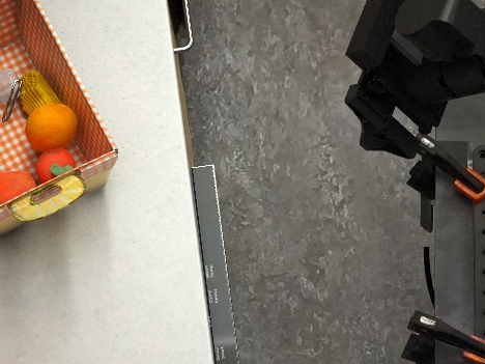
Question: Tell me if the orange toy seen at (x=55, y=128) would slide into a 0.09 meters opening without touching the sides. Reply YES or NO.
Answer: YES.

